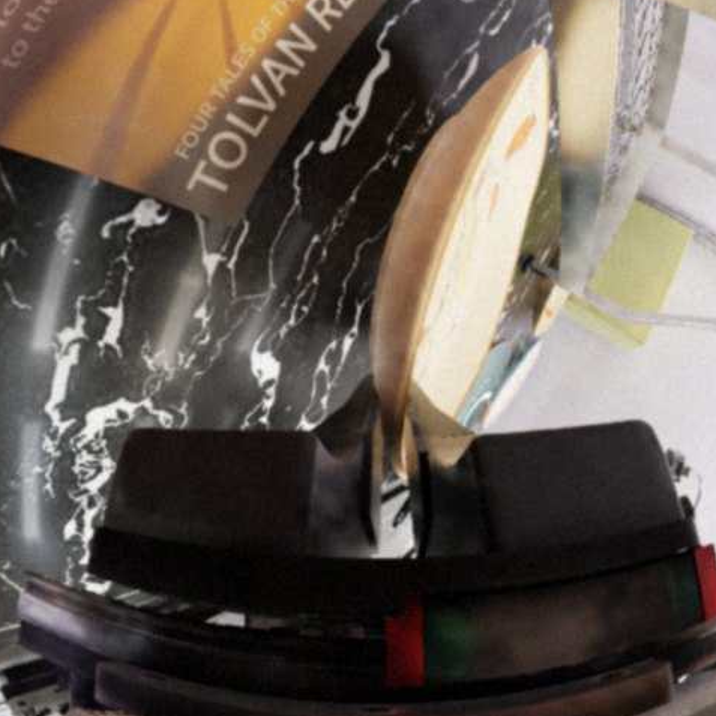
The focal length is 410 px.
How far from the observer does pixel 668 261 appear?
63.9 cm

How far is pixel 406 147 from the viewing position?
18.1 centimetres

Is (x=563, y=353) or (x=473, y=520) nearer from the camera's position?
(x=473, y=520)

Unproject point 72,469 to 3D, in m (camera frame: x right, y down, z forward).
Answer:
(-0.117, 0.046, 0.136)

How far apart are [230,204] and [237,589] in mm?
111

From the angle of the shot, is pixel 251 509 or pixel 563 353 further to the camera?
pixel 563 353

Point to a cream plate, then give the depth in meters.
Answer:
[457,282], 0.194 meters

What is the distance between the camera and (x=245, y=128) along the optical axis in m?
0.101

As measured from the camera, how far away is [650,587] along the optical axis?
0.082 ft

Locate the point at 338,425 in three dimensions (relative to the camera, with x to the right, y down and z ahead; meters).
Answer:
(-0.005, 0.016, 0.095)

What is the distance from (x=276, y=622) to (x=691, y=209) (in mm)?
1084

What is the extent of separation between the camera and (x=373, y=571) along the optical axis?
0.094ft

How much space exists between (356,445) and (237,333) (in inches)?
4.24

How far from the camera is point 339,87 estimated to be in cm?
13.3

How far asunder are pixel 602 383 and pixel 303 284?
0.914 meters

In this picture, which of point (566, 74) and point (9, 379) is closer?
point (9, 379)

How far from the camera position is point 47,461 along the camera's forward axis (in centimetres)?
12.4

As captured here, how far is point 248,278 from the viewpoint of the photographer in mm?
159
